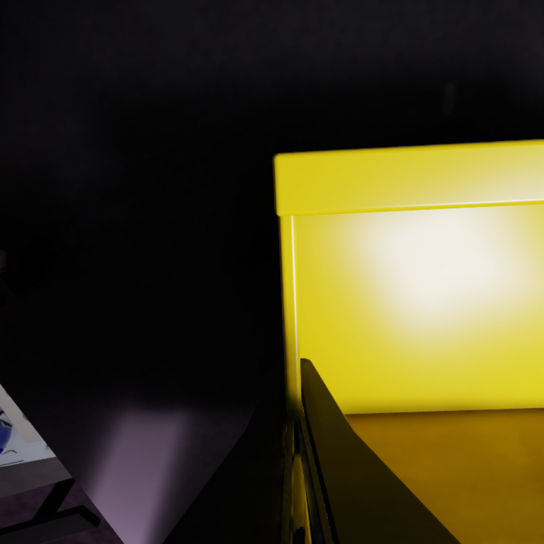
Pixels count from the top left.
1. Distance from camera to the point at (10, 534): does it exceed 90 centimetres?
No
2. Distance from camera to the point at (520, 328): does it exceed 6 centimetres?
Yes
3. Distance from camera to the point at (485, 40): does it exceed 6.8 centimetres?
Yes
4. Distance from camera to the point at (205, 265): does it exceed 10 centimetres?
Yes
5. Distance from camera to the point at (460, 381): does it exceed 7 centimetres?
Yes
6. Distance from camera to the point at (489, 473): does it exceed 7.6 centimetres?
Yes
